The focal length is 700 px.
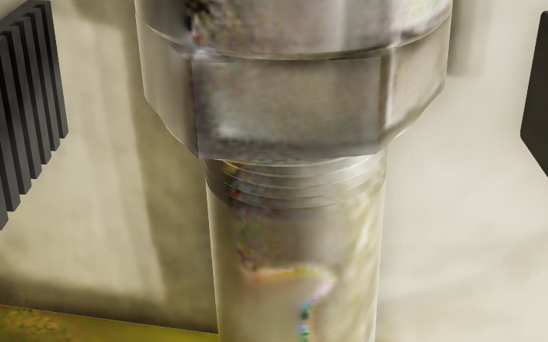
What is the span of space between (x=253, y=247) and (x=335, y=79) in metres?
0.033

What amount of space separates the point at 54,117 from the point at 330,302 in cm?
5.0

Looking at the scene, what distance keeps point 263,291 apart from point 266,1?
0.048 meters

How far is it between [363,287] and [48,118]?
0.178 feet

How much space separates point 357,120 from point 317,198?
1.8 centimetres

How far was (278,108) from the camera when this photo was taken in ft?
0.281

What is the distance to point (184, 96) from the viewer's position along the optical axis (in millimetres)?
89

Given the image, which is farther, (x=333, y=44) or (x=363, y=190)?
(x=363, y=190)

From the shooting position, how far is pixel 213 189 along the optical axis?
0.107 m

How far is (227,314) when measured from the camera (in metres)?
0.117

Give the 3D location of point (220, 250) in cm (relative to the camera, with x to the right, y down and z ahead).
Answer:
(-0.8, 1.3, 11.1)

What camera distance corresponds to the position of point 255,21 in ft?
0.259

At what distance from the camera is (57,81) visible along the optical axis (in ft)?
0.336

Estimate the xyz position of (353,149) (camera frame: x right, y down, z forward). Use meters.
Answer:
(0.010, -0.003, 0.088)

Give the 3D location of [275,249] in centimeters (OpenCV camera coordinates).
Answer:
(0.0, 1.2, 10.3)

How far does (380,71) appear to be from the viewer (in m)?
0.083

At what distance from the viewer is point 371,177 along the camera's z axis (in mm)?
104

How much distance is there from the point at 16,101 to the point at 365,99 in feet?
0.140

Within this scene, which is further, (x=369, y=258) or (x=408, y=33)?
(x=369, y=258)

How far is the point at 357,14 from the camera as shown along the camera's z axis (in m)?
0.079

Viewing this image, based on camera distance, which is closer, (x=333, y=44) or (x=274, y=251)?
(x=333, y=44)
